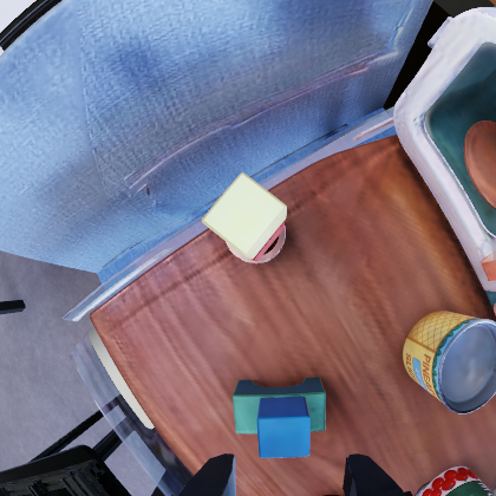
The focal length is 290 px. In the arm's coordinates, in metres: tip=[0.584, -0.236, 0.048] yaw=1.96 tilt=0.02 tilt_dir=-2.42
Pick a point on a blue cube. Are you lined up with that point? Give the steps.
Blue cube: pixel (285, 436)
Going straight down, the gripper lands at: (289, 443)
Gap right in the picture ≈ -0.003 m
Gap up in the picture ≈ 0.004 m
Picture right, in the arm's axes = (cos(yaw), sin(yaw)) = (cos(1.96), sin(1.96)) = (-0.379, 0.925)
Picture up, in the arm's axes = (-sin(yaw), cos(yaw)) = (-0.925, -0.379)
Move = gap right × picture right + gap up × picture up = -0.003 × (-0.379, 0.925) + 0.004 × (-0.925, -0.379) = (-0.003, -0.004) m
Target = tip + move = (0.584, -0.236) + (-0.003, -0.004) = (0.581, -0.240) m
Distance to move = √((-0.003)² + (-0.004)²) = 0.005 m
Lined up (within 0.02 m)? 0.005 < 0.02, so yes
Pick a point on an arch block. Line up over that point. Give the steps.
Arch block: pixel (245, 390)
Going straight down, the gripper lands at: (289, 443)
Gap right in the picture ≈ -0.029 m
Gap up in the picture ≈ 0.017 m
Picture right, in the arm's axes = (cos(yaw), sin(yaw)) = (cos(1.96), sin(1.96)) = (-0.379, 0.925)
Picture up, in the arm's axes = (-sin(yaw), cos(yaw)) = (-0.925, -0.379)
Move = gap right × picture right + gap up × picture up = -0.029 × (-0.379, 0.925) + 0.017 × (-0.925, -0.379) = (-0.005, -0.033) m
Target = tip + move = (0.584, -0.236) + (-0.005, -0.033) = (0.579, -0.269) m
Distance to move = √((-0.005)² + (-0.033)²) = 0.033 m
Lined up before the move (within 0.02 m)? 0.033 ≥ 0.02, so no
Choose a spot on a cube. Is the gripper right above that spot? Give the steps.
Cube: pixel (253, 214)
Going straight down, the gripper lands at: (289, 443)
Gap right in the picture ≈ -0.018 m
Gap up in the picture ≈ 0.124 m
Picture right, in the arm's axes = (cos(yaw), sin(yaw)) = (cos(1.96), sin(1.96)) = (-0.379, 0.925)
Picture up, in the arm's axes = (-sin(yaw), cos(yaw)) = (-0.925, -0.379)
Move = gap right × picture right + gap up × picture up = -0.018 × (-0.379, 0.925) + 0.124 × (-0.925, -0.379) = (-0.108, -0.064) m
Target = tip + move = (0.584, -0.236) + (-0.108, -0.064) = (0.476, -0.300) m
Distance to move = √((-0.108)² + (-0.064)²) = 0.126 m
Lined up (within 0.02 m)? 0.126 ≥ 0.02, so no
